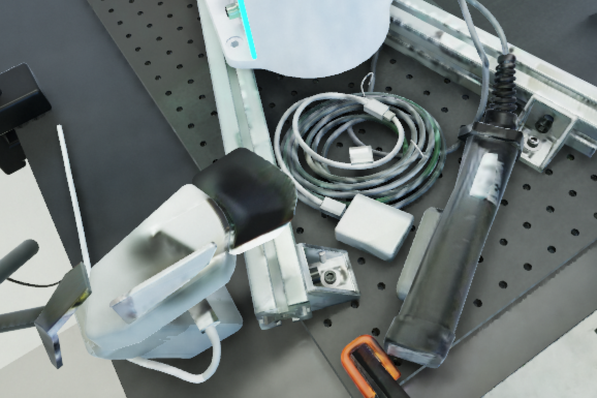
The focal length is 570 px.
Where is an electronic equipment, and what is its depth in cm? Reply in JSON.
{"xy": [200, 227], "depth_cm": 32.8}
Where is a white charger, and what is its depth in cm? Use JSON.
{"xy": [389, 227], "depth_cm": 44.3}
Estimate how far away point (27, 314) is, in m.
0.272
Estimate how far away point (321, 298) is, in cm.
41.4
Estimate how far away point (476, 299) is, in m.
0.428
